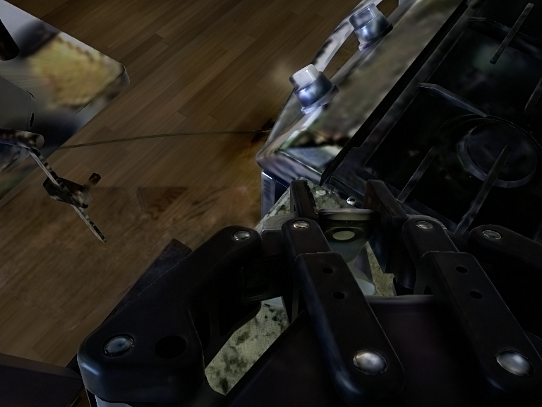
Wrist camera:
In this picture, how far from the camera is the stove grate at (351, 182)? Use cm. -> 38.2 centimetres
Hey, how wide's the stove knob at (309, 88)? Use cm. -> 3.9 centimetres
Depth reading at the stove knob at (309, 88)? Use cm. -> 43.7 centimetres
